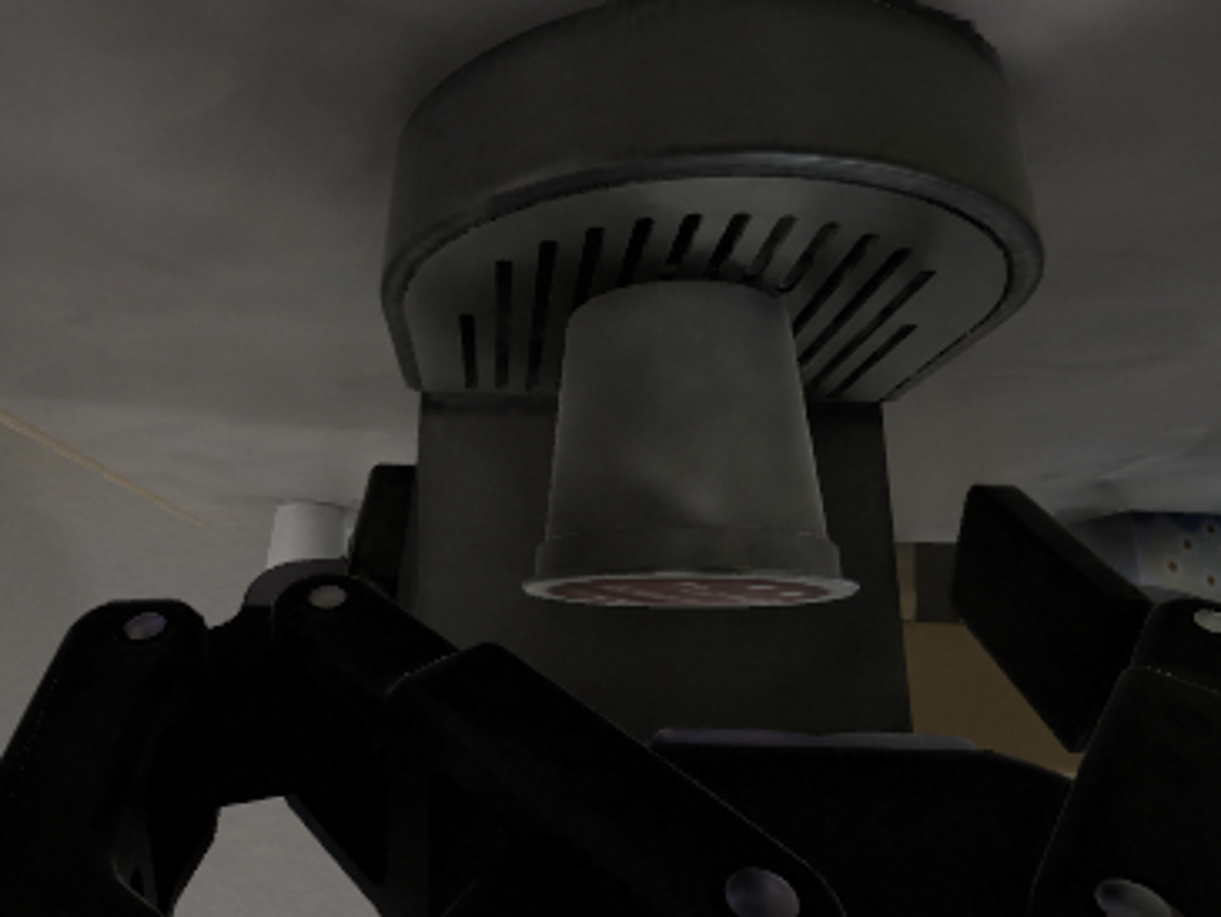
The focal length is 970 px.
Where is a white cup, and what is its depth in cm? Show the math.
Position in the image: (707, 396)
Edge pixels: (690, 281), (690, 605)
Apparent size = 605 - 281 = 324 px
Physical size: about 4.9 cm
Depth = focal length * physical size / apparent size = 970 * 4.9 / 324 = 14.7 cm
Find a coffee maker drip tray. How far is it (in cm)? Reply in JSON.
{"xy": [674, 162], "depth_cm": 12.0}
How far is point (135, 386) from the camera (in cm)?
31.9
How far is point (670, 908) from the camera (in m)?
0.065
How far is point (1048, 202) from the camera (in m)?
0.187
